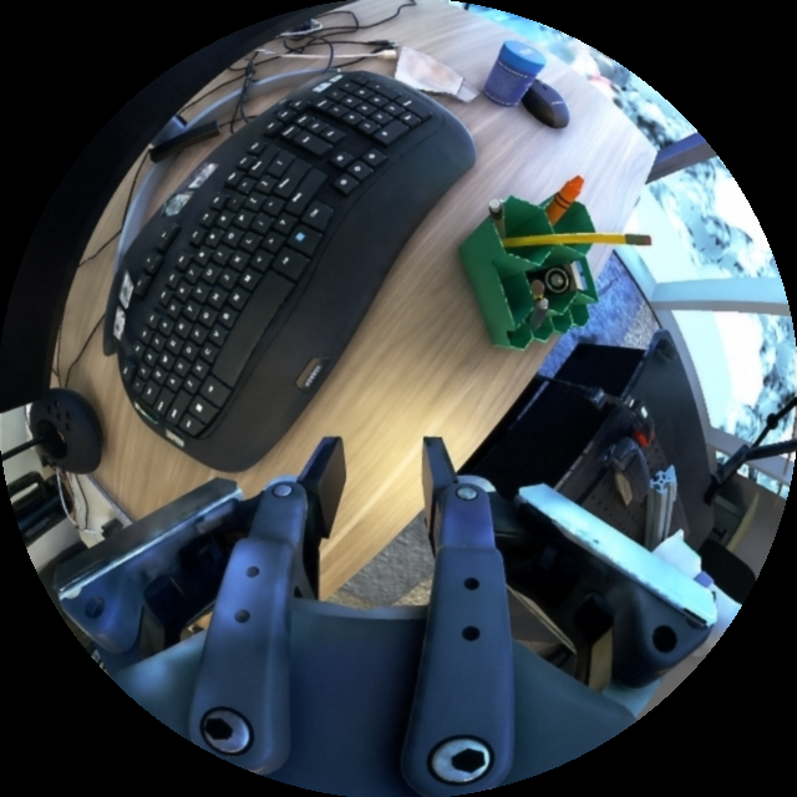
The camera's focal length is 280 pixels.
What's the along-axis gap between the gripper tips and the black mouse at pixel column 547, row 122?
0.193 meters.

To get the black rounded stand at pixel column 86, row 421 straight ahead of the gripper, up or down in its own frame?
In the gripper's own frame, pointing straight at the black rounded stand at pixel column 86, row 421 requires the gripper to move down.

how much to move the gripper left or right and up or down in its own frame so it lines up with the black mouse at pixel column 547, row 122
Aligning the claw with the black mouse at pixel column 547, row 122 in the gripper's frame takes 0.204 meters to the right and 0.350 meters up.

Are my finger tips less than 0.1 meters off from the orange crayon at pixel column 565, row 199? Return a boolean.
False

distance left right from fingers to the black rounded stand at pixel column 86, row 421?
Best guess: 0.437 meters to the left.

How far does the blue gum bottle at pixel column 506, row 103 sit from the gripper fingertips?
0.438 meters, roughly.

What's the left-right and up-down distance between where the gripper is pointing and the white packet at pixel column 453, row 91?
Slide 0.075 meters to the right and 0.366 meters up.

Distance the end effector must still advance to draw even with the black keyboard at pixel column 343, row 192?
The black keyboard at pixel column 343, row 192: 0.135 meters.

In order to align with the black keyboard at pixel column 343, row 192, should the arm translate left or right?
Left, judging by the image.

